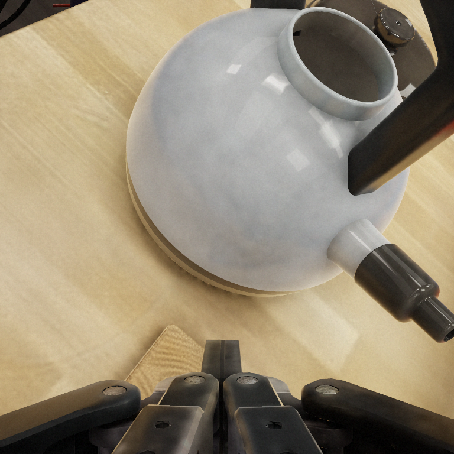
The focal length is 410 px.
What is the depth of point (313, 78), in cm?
13.7
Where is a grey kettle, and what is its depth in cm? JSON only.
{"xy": [259, 184], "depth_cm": 14.5}
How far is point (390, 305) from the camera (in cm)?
13.9
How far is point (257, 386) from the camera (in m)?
0.096
